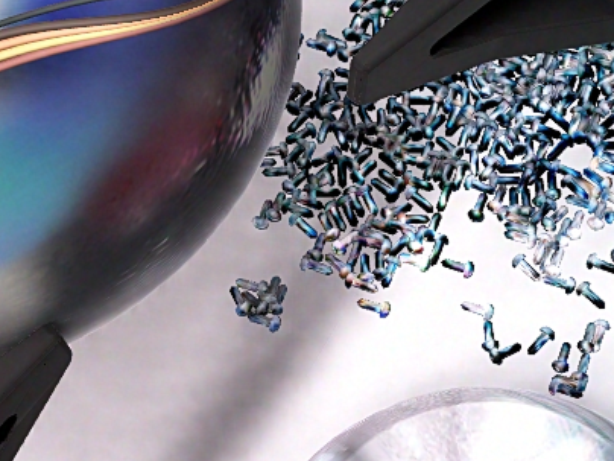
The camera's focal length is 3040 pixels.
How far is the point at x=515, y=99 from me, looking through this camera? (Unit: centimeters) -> 71.8 centimeters
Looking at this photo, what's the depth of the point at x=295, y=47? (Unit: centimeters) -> 53.2 centimeters
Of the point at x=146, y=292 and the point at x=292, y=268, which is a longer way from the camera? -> the point at x=292, y=268
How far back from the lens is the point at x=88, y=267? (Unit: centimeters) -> 50.3 centimeters
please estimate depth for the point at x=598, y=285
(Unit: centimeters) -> 70.0 centimeters
